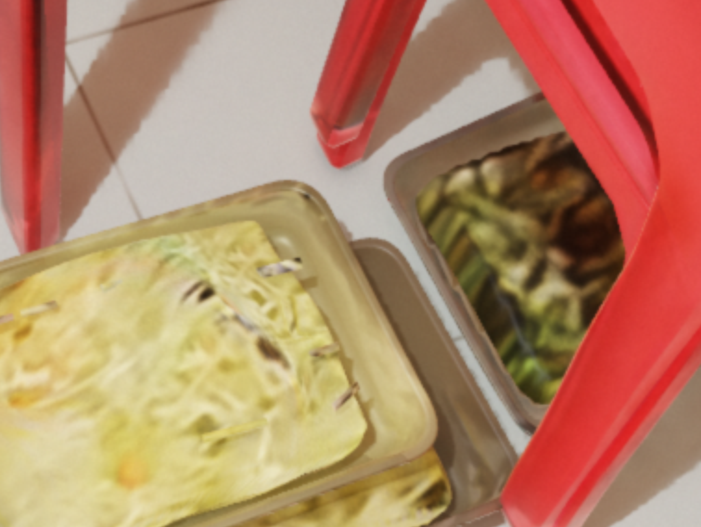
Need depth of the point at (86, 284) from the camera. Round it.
1.3 m
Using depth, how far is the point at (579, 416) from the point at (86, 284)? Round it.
0.4 m
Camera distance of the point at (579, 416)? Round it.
1.2 m
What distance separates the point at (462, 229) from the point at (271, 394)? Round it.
0.3 m
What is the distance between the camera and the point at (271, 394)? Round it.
1.3 m
